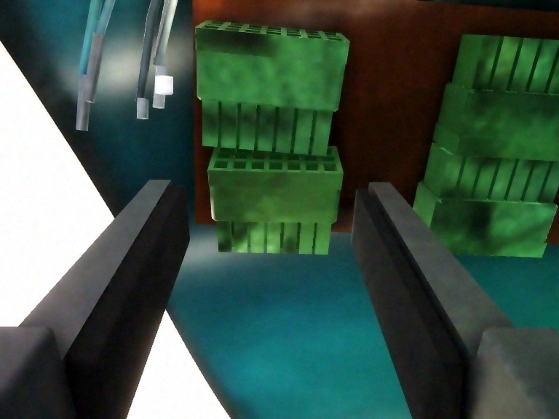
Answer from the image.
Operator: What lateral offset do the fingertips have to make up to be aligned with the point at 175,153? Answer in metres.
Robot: 0.024 m left
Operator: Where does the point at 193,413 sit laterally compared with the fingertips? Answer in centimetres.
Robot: 2.7 cm left
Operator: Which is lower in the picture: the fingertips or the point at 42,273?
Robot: The point at 42,273
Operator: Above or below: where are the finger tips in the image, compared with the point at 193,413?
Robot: Above
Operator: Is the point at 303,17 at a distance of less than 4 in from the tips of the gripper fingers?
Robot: Yes
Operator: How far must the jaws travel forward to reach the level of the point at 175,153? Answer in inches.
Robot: 1.1 in
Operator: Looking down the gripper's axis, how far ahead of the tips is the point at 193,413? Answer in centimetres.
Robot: 2.4 cm
